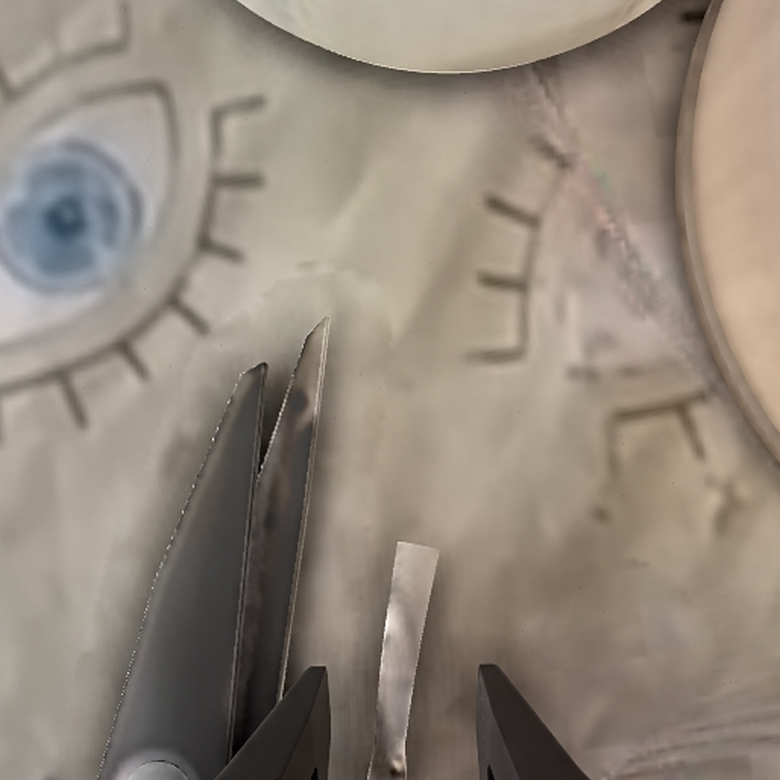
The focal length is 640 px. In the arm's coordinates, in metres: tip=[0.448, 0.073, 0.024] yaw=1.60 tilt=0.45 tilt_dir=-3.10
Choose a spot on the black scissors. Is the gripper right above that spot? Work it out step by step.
Black scissors: at (229, 578)
Spot straight below the gripper: (403, 687)
Gap right in the picture ≈ -0.030 m
Gap up in the picture ≈ 0.019 m
Picture right, in the arm's axes = (cos(yaw), sin(yaw)) = (cos(1.60), sin(1.60)) = (-0.029, 1.000)
Picture up, in the arm's axes = (-sin(yaw), cos(yaw)) = (-1.000, -0.029)
Move = gap right × picture right + gap up × picture up = -0.030 × (-0.029, 1.000) + 0.019 × (-1.000, -0.029) = (-0.018, -0.031) m
Goal = tip + move = (0.448, 0.073) + (-0.018, -0.031) = (0.430, 0.042) m
Distance to move = √((-0.018)² + (-0.031)²) = 0.036 m
Lined up (within 0.02 m)? 0.036 ≥ 0.02, so no
